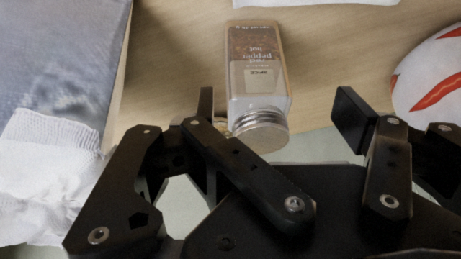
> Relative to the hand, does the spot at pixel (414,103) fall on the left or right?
right
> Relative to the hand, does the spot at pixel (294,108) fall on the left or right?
right
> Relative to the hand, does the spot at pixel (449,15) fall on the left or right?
right
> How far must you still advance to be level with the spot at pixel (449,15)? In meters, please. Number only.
0.10
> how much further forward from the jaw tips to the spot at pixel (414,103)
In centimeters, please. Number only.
7
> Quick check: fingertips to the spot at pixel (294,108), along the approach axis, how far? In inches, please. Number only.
6
